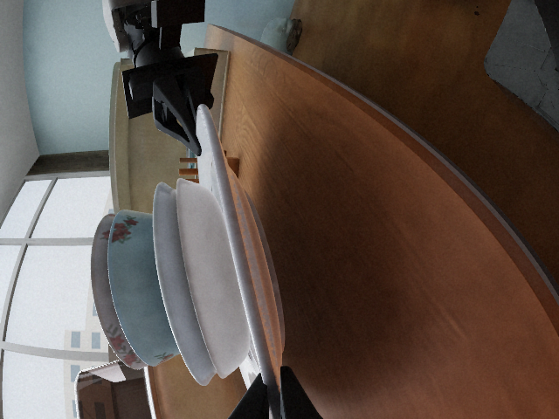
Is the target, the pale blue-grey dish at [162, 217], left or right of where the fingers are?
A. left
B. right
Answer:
A
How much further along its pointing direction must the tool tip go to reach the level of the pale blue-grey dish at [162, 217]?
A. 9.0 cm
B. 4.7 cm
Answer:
B
